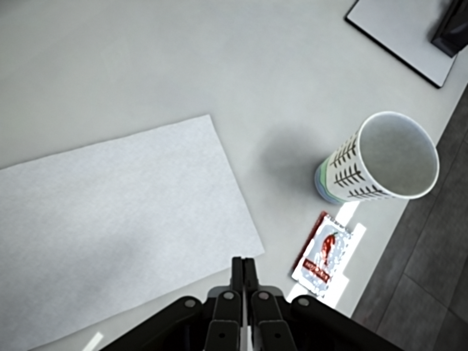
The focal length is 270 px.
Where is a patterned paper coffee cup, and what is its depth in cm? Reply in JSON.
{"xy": [400, 159], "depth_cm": 30.5}
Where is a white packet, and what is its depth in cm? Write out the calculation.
Location: (317, 260)
Opposite edges: (308, 287), (341, 224)
Apparent size = sqrt((341 - 308)^2 + (287 - 224)^2) = 71 px
Real size: about 8.9 cm
Depth = focal length * real size / apparent size = 270 * 8.9 / 71 = 33.8 cm
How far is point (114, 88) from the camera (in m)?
0.34
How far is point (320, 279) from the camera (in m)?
0.32
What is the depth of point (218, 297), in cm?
13.2
